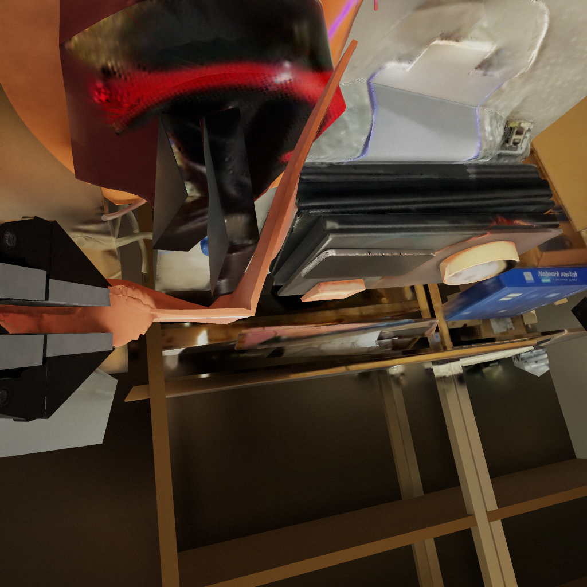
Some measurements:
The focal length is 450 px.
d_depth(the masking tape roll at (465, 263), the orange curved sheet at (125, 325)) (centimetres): 41.8
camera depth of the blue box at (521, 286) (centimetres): 126.3
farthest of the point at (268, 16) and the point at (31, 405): point at (268, 16)
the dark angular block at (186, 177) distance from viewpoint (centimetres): 21.2
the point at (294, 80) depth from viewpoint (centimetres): 22.1
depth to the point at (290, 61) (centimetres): 21.5
